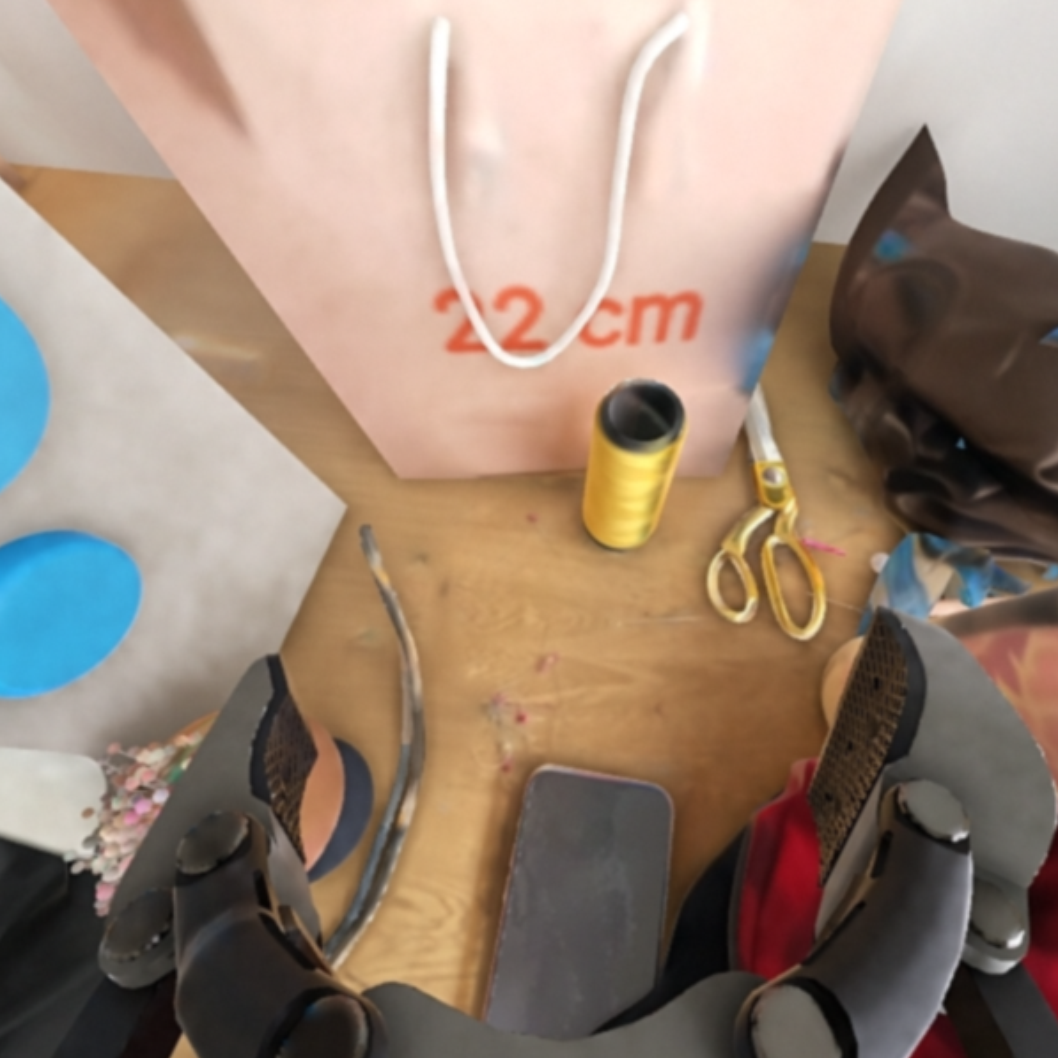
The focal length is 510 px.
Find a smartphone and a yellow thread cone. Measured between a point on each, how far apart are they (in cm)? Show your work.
Smartphone: at (578, 892), depth ≈ 25.0 cm
Yellow thread cone: at (622, 470), depth ≈ 23.2 cm
Gap in the image plane ≈ 20.8 cm
Depth gap = 25.0 - 23.2 = 1.8 cm
Distance = sqrt(gap in the image plane^2 + depth gap^2) = sqrt(20.8^2 + 1.8^2) = 20.9 cm
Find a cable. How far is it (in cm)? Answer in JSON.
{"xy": [406, 709], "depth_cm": 28.4}
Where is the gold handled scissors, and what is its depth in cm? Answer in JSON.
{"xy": [773, 488], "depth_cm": 34.3}
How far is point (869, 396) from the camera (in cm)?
35.9
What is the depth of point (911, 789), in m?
0.07
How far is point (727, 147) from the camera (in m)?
0.18
